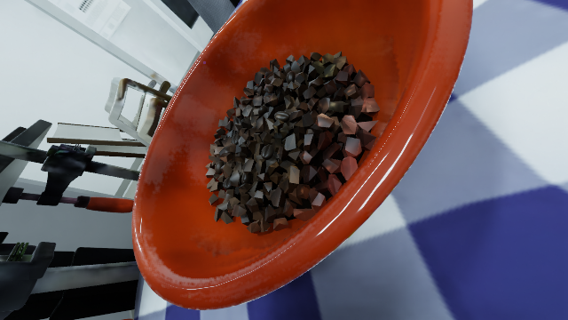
Measured point to point, the spot at [94, 165] and the coffee beans seen at [314, 103] are three hundred sixty-nine millimetres apart.
The range from the camera to the spot at [480, 150] is sixty-seven millimetres.
The distance from the camera to the wooden chair seen at [113, 138] is one thousand two hundred fifty-eight millimetres.
From the lens, the coffee beans seen at [314, 103] is about ninety-eight millimetres away.
The additional distance from the camera to the spot at [248, 44], beyond the spot at [399, 316], is seventy-three millimetres.
